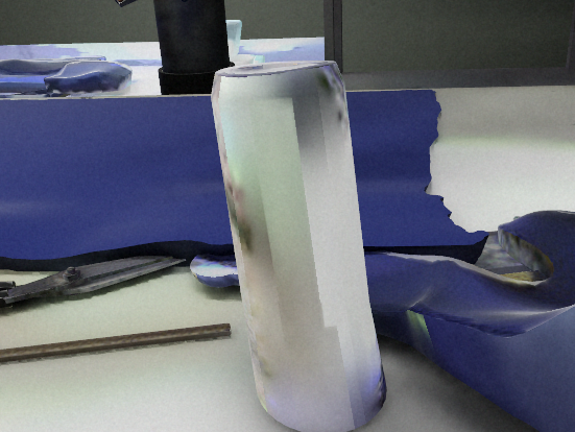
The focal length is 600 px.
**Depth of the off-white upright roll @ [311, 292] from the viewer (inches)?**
11.1

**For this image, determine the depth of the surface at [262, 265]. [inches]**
11.2

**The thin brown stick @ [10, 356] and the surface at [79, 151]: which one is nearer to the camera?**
thin brown stick @ [10, 356]

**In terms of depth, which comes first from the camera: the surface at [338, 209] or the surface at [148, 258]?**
surface at [338, 209]

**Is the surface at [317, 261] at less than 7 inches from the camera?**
no

